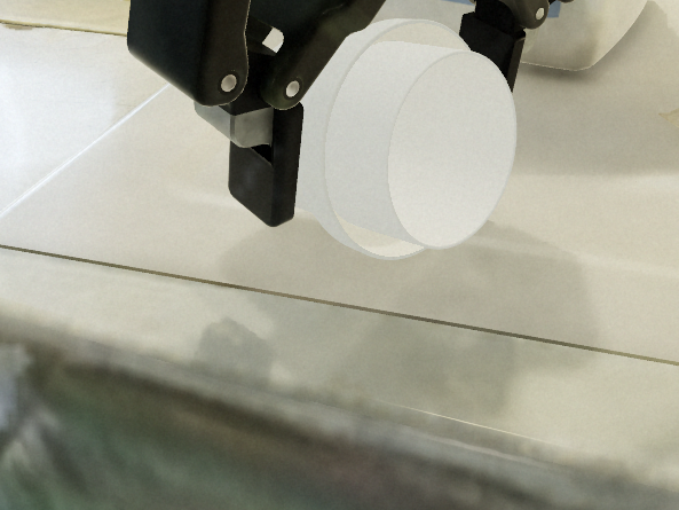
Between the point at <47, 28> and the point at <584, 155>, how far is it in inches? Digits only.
20
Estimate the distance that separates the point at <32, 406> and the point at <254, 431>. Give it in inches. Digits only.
3
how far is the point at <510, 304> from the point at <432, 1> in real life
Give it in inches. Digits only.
8
